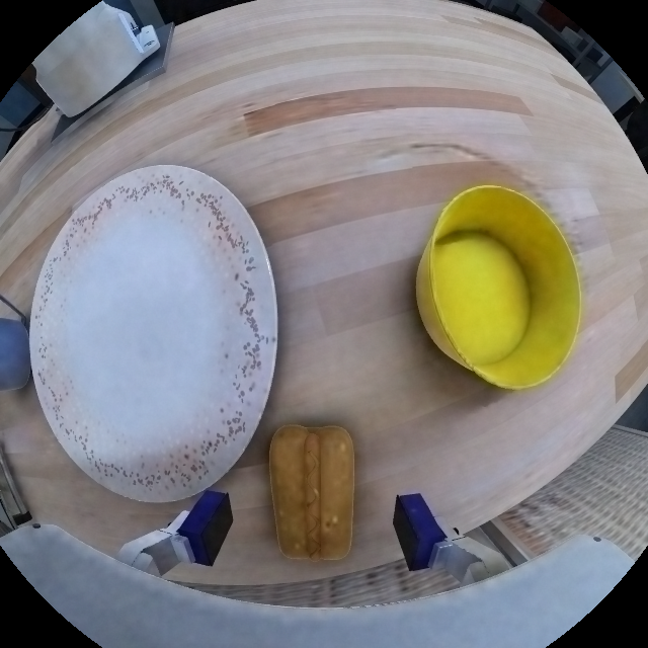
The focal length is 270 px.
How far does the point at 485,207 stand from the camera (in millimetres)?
141

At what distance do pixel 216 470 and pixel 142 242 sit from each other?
171 mm

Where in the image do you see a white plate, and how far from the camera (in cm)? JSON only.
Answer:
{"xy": [172, 256], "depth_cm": 16.7}

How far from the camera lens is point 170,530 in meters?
0.072

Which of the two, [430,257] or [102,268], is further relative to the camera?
[102,268]

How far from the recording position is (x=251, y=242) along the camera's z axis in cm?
15.1

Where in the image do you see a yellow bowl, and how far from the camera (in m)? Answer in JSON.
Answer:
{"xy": [489, 259], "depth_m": 0.167}

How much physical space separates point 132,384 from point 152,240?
0.354ft

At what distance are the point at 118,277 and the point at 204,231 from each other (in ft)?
0.274

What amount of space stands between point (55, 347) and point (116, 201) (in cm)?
14.2

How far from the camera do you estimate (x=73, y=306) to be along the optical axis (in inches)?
6.49

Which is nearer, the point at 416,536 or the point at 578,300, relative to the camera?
the point at 416,536

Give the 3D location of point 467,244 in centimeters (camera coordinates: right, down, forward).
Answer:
(10.1, -5.6, 16.7)

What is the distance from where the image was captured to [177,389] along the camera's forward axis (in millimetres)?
161

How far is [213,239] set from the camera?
0.160 metres

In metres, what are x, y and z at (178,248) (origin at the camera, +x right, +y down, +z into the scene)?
(-0.103, -0.053, 0.167)

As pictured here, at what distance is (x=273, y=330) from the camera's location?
0.476 feet

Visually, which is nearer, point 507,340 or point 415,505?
point 415,505

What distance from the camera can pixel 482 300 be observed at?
0.165 metres
